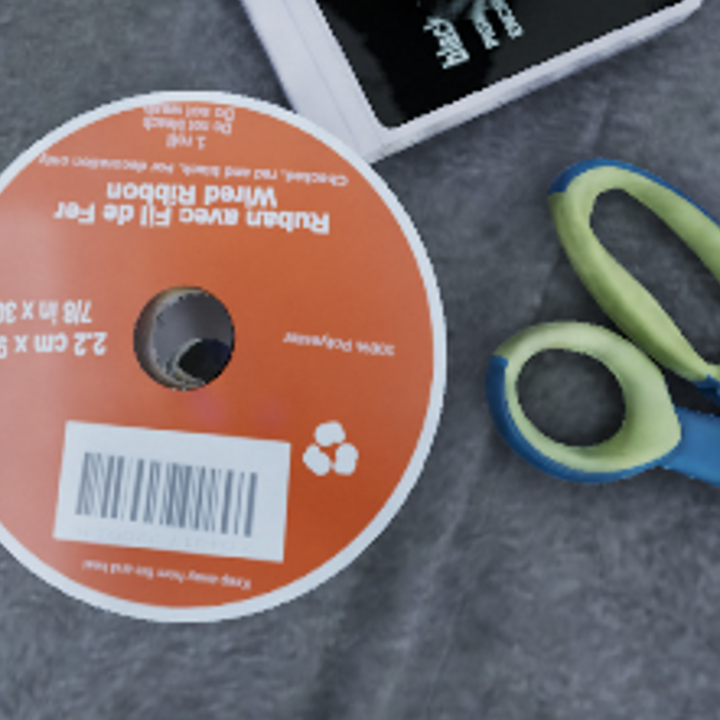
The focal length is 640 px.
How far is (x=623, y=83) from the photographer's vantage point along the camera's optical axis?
0.659ft

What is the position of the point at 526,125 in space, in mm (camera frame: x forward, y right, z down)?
(197, 49, -75)

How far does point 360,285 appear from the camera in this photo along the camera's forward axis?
0.407 ft

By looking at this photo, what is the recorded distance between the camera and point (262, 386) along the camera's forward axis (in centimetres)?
12.2

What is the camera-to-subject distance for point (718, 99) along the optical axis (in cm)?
20.9

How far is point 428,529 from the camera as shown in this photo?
0.630ft

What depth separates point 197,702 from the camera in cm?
18.8

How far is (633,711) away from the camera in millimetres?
206

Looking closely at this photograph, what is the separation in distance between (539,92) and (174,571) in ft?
0.557

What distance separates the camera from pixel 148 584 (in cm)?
12.1

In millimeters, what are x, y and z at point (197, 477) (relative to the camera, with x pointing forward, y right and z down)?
(121, -32, 20)

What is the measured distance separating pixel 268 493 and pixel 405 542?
0.257 ft
